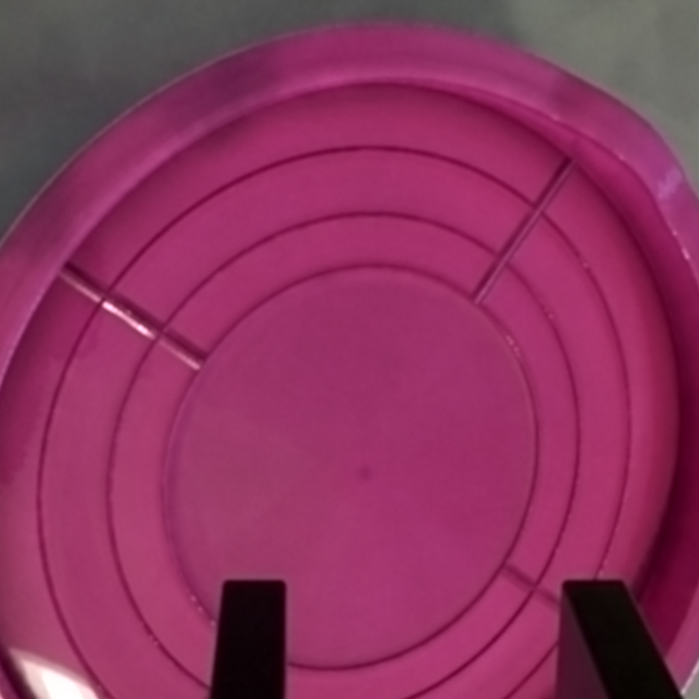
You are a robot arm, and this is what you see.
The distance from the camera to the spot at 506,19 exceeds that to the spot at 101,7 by 45 mm.
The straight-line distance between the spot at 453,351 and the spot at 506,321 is 14 mm.
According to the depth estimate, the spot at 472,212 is 243 mm from the camera.
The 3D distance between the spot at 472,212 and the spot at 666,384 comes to 64 mm.
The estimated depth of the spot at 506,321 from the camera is 252 mm.
